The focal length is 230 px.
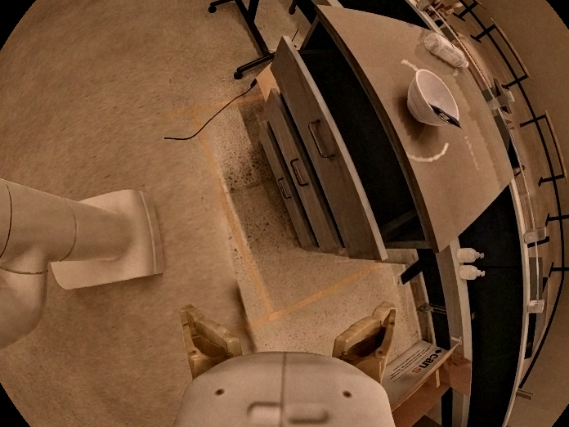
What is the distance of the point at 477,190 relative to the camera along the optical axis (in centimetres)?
44.7

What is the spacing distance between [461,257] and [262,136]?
115.5 centimetres

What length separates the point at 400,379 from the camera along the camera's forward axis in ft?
3.325

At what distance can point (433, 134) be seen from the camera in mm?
417

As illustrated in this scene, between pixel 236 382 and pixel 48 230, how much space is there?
1.578ft

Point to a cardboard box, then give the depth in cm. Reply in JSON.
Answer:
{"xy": [415, 395], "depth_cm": 113.2}

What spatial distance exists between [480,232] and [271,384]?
3.887 ft

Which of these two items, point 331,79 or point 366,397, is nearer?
point 366,397

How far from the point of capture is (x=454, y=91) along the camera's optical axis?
1.599ft

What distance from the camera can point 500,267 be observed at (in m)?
0.718

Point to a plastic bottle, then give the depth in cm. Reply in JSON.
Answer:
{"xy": [433, 45], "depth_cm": 45.8}

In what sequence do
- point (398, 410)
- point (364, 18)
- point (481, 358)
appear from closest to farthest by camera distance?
point (364, 18) < point (481, 358) < point (398, 410)

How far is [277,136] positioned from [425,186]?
0.605 metres

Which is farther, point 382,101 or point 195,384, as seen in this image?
point 382,101

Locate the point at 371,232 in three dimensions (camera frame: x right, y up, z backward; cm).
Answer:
(19.1, -4.2, -48.0)

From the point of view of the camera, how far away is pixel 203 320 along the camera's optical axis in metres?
0.140

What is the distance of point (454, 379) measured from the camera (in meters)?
0.957

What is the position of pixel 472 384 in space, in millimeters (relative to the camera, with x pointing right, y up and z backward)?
(1316, -1203, -911)

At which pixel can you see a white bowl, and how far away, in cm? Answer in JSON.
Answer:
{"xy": [426, 79], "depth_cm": 37.2}

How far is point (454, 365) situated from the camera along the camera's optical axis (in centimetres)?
96.4
